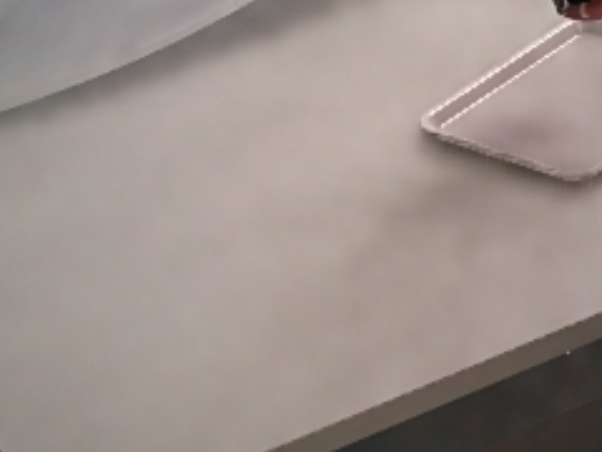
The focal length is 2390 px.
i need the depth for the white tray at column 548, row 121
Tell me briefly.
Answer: Close to 2.10 m.
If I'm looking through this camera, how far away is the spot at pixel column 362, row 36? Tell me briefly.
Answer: 2.29 m from the camera.
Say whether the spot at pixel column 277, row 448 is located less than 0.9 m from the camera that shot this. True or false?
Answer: False.
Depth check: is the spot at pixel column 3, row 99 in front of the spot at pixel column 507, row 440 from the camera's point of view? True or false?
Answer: True.
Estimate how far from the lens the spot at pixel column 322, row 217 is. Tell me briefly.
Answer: About 2.00 m from the camera.
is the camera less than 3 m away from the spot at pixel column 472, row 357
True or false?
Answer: True.
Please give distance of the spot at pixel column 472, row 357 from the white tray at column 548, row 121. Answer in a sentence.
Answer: I'd say 0.36 m.
